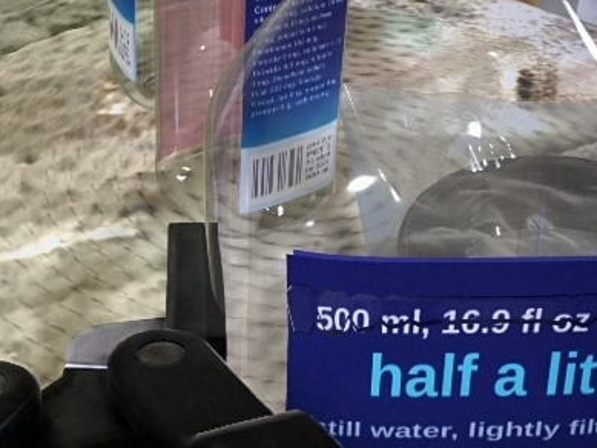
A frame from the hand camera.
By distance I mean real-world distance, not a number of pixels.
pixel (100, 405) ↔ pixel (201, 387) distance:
14mm
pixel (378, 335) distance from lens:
125mm
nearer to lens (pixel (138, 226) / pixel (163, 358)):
pixel (163, 358)
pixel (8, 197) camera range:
451mm
